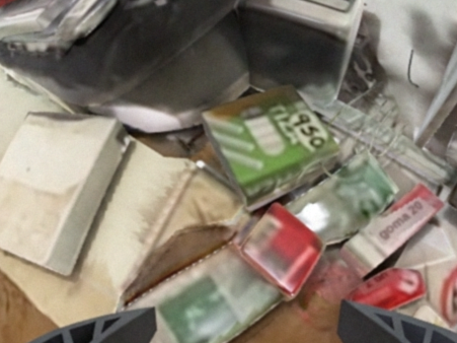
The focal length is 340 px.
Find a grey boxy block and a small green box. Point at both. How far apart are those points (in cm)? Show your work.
Grey boxy block: pixel (286, 41), depth ≈ 19.5 cm
Small green box: pixel (274, 144), depth ≈ 20.5 cm
Gap in the image plane ≈ 6.6 cm
Depth gap = 20.5 - 19.5 = 1.0 cm
Distance = √(gap in the image plane² + depth gap²) = √(6.6² + 1.0²) = 6.7 cm
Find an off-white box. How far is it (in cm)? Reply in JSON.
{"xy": [47, 193], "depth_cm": 19.1}
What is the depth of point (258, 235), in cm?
17.7
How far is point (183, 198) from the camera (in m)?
0.214
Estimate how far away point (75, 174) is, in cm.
19.5
